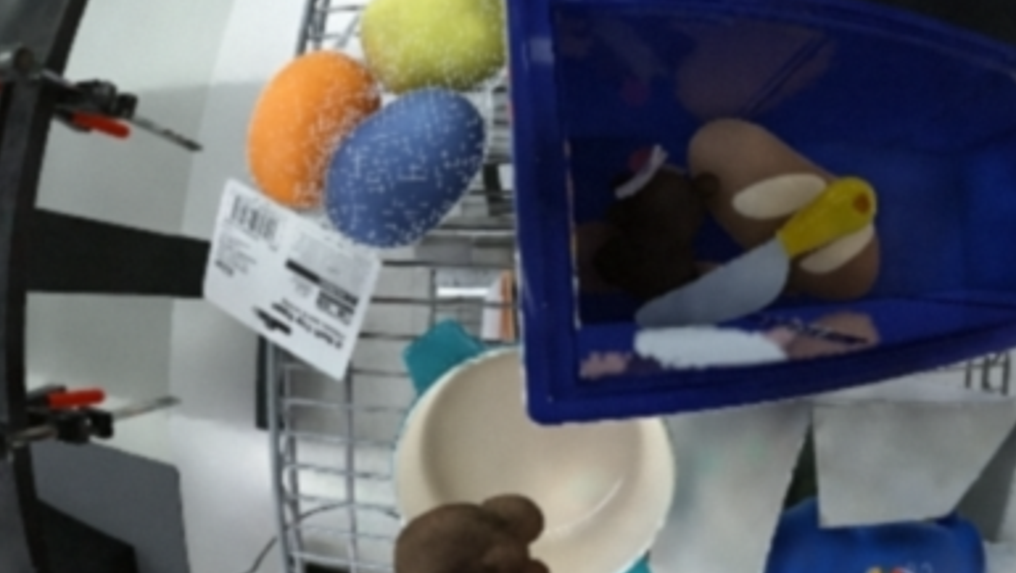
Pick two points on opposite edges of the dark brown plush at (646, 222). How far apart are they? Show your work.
Real size ≈ 4.4 cm
Endpoints: (604, 213), (696, 234)
Apparent size = √((696 - 604)² + (234 - 213)²) = 94 px
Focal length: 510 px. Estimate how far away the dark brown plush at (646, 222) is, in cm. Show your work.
Distance = focal length · real size / apparent size = 510 · 4.4 / 94 = 23.9 cm
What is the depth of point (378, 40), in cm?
22.3
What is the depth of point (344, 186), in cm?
21.3
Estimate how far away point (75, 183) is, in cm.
102.5
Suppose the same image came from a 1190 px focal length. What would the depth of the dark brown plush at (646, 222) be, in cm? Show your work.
Distance = focal length · real size / apparent size = 1190 · 4.4 / 94 = 55.7 cm
